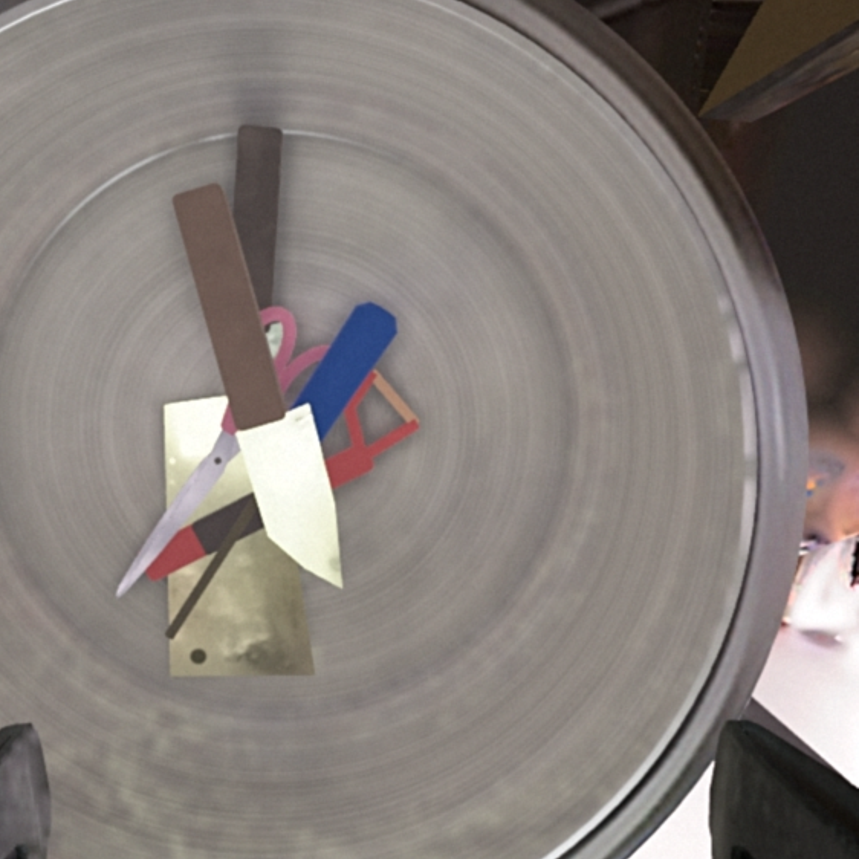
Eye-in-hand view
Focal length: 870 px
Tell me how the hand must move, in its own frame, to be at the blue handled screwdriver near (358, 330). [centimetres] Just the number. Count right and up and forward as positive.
[-0.5, -6.4, 38.4]
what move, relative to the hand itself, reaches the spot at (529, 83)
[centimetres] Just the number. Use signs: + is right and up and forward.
[6.4, 6.4, 29.4]
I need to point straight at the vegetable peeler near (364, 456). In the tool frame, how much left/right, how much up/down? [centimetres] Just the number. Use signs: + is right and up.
[-0.2, -13.7]
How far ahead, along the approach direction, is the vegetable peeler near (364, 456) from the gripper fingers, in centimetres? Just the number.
37.9
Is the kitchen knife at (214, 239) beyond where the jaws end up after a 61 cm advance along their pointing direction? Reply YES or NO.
NO
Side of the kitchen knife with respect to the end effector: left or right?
left
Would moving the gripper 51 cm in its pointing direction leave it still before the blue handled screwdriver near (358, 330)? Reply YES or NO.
NO
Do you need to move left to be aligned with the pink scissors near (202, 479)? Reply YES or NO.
YES
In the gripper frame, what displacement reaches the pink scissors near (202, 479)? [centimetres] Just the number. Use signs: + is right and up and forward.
[-9.4, -14.6, 36.9]
